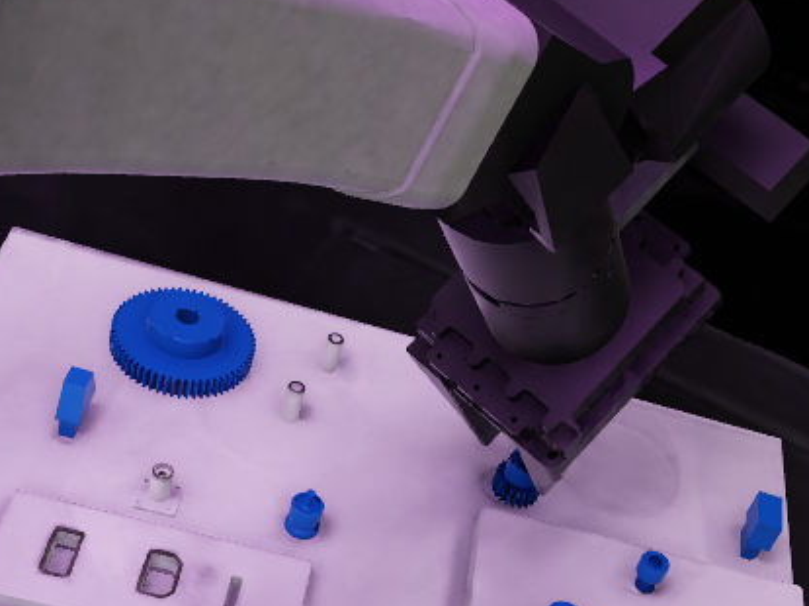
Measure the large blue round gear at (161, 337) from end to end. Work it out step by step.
Real span ≈ 6.1 cm
Edge pixels: (111, 325), (251, 360)
Span in pixels = √((251 − 111)² + (360 − 325)²) = 144 px
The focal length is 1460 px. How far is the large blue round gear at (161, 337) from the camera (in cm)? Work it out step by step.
Distance = focal length × real span / span in pixels = 1460 × 6.1 / 144 = 61.8 cm
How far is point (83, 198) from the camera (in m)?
0.713
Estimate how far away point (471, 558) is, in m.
0.621
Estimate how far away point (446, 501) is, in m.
0.644
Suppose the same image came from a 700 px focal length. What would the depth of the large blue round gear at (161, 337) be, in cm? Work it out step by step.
Distance = focal length × real span / span in pixels = 700 × 6.1 / 144 = 29.7 cm
